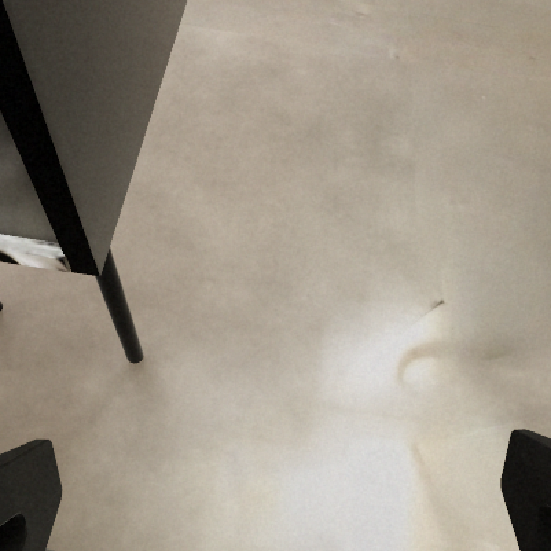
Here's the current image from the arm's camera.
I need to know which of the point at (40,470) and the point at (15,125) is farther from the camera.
point at (15,125)
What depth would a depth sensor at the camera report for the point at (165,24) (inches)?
12.0
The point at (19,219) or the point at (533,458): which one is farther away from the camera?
point at (19,219)
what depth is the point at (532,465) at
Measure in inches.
3.5
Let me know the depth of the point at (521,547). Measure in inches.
3.6
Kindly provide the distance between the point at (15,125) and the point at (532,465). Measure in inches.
6.7
